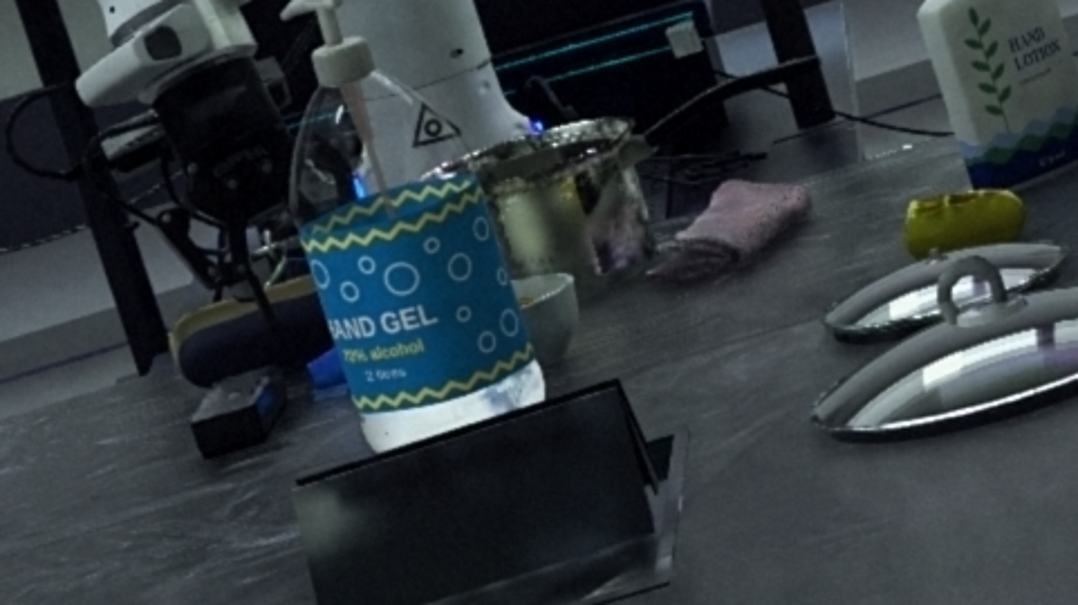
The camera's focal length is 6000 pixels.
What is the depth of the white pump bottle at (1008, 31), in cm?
429.2
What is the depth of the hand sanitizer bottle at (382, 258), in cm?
387.3
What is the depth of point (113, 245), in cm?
492.7
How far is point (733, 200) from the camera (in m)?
4.241
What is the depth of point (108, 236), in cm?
492.6
